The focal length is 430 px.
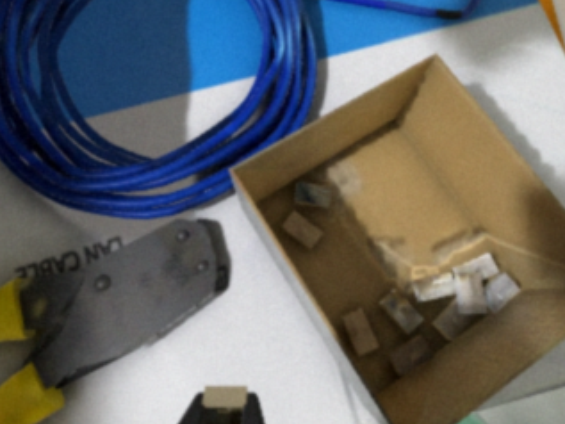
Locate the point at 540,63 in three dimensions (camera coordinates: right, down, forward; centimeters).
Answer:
(17.0, -9.9, 28.4)

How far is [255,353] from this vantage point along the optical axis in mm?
249

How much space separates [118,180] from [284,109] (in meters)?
0.107

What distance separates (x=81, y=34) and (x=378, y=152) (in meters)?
0.216

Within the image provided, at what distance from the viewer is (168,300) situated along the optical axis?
0.240 meters

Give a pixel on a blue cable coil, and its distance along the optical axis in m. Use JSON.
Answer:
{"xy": [90, 189], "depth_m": 0.242}

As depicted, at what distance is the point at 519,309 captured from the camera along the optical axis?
9.17 inches

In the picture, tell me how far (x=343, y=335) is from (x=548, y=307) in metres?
0.101

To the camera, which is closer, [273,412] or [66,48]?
[273,412]

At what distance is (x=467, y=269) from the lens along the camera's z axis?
0.249 metres

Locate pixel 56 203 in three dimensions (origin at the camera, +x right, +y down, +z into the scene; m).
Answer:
(-0.139, -0.006, 0.263)

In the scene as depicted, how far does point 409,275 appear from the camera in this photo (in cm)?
25.6

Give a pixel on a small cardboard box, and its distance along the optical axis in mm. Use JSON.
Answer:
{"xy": [412, 166], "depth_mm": 269}

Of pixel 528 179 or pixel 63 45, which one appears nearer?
pixel 528 179

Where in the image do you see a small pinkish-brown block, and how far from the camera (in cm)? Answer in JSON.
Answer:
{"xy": [307, 232], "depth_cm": 25.0}

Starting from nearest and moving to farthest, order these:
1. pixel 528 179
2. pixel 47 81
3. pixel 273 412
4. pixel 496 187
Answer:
pixel 528 179, pixel 496 187, pixel 273 412, pixel 47 81

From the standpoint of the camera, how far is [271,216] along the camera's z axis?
0.857ft

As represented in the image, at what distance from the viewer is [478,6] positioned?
0.957ft

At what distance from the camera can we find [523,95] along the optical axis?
280 mm

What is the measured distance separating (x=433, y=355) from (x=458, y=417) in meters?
0.078
